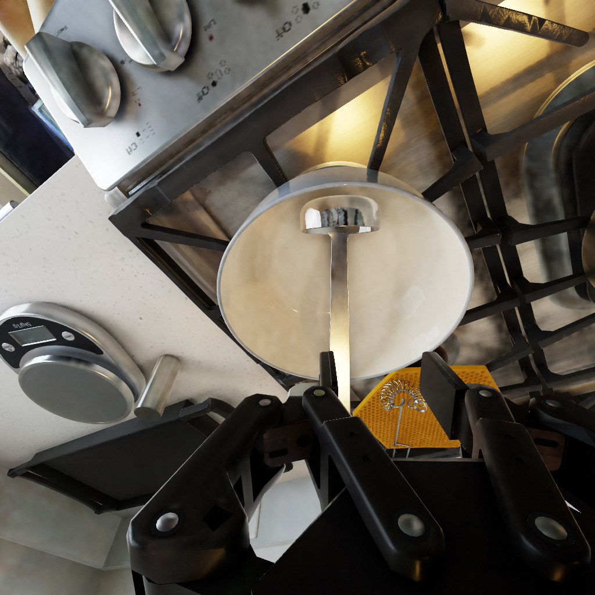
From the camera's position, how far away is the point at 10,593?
0.66 metres

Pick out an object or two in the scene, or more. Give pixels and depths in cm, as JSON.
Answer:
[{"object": "silver utensil", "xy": [336, 223], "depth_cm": 21.3}, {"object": "small silver cylinder", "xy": [156, 399], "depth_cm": 40.3}, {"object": "range knob", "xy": [86, 88], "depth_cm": 23.1}, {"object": "silver kitchen scale", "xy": [61, 362], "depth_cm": 41.1}]

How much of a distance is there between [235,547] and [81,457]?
72.3 cm

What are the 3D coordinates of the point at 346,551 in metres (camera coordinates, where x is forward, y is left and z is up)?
(0.066, -0.009, -0.050)

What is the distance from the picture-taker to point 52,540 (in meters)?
0.73

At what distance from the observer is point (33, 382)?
0.44 meters

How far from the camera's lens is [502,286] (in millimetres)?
329

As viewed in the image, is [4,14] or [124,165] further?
[4,14]

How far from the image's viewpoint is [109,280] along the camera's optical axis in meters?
0.38

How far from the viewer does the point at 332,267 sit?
272 mm

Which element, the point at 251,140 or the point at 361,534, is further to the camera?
the point at 251,140

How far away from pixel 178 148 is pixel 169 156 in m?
0.01

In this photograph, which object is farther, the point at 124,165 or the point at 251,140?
the point at 124,165

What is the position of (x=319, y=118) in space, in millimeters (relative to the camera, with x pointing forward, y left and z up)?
(296, -20, 157)

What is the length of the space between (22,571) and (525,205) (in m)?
1.07

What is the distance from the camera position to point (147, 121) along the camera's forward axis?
0.25 m

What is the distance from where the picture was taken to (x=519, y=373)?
0.49m

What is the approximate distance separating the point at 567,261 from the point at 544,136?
143 millimetres
